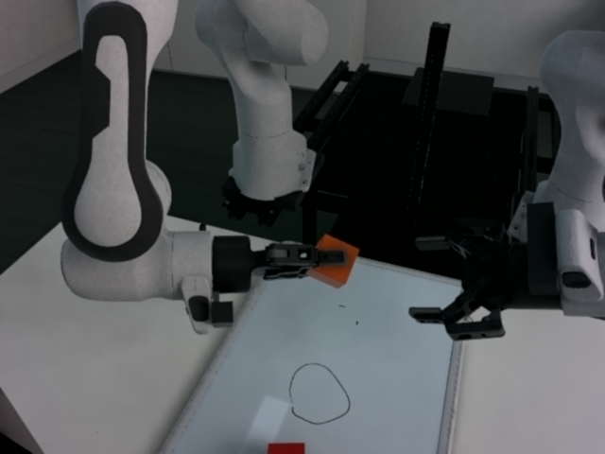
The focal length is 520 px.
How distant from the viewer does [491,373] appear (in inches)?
33.75

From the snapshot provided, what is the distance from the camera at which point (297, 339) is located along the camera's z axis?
894mm

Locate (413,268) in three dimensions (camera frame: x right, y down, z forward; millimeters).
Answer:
(307, 114, 1429)

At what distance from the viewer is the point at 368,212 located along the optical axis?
1.166m

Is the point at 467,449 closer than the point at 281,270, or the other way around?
the point at 281,270

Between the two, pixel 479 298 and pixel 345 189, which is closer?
pixel 479 298

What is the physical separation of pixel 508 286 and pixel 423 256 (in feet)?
2.747

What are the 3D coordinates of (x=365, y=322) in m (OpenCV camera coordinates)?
(0.112, 0.170, 0.923)

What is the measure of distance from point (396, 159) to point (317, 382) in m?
0.678

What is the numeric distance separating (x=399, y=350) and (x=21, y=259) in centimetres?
78.4

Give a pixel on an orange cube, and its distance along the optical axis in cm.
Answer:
(330, 275), 65.9 cm

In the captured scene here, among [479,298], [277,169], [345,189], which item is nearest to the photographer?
[479,298]

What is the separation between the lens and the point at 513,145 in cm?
136.6

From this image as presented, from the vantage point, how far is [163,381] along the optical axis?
847mm

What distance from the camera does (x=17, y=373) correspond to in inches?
33.85

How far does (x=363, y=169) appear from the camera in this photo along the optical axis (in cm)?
127.8

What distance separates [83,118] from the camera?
1.666ft

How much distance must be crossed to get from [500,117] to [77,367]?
1.255 metres
